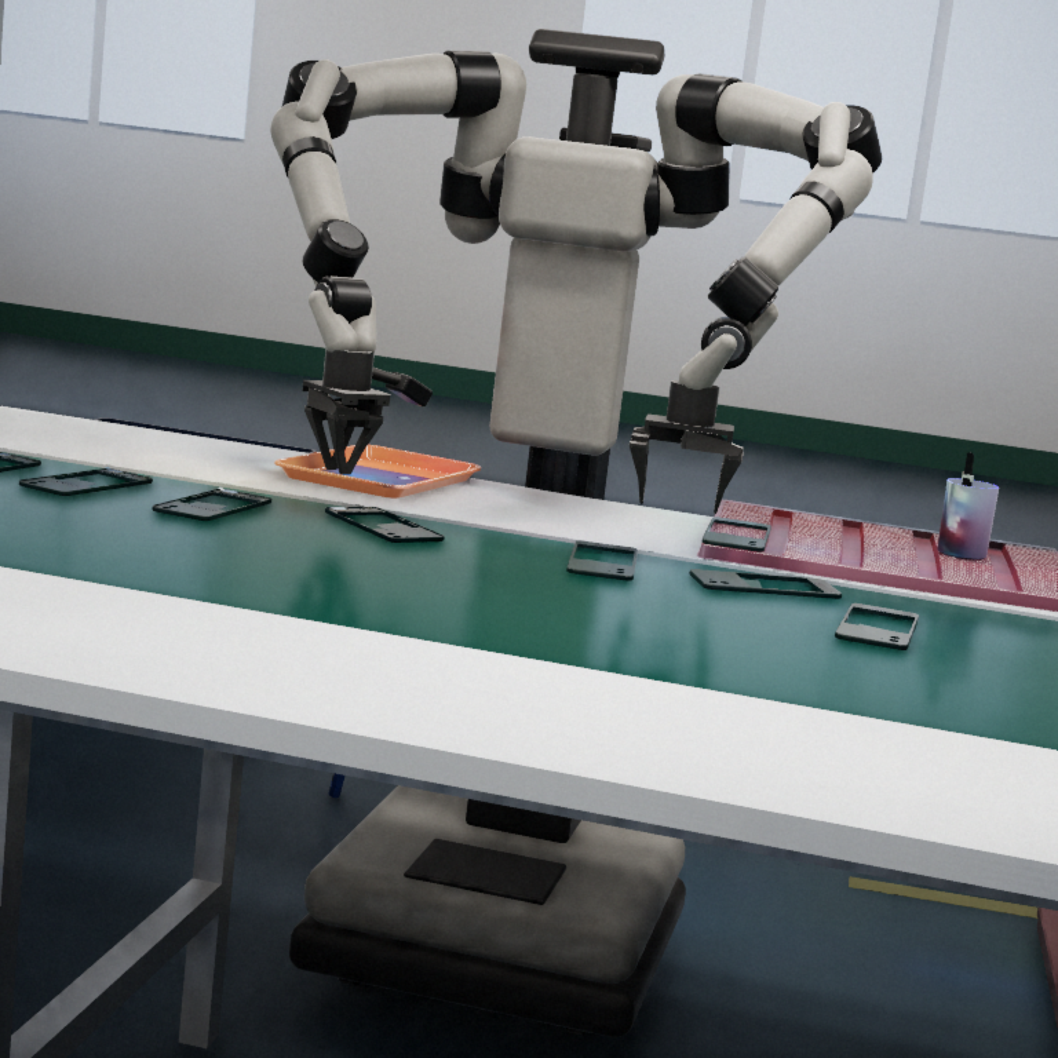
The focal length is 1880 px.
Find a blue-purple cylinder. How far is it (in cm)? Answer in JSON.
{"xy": [960, 513], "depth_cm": 230.8}
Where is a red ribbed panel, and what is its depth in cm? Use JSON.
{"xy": [852, 537], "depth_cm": 242.1}
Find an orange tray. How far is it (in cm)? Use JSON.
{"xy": [376, 456], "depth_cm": 260.5}
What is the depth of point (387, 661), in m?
1.621
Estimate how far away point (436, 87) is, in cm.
245.8
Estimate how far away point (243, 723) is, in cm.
143.5
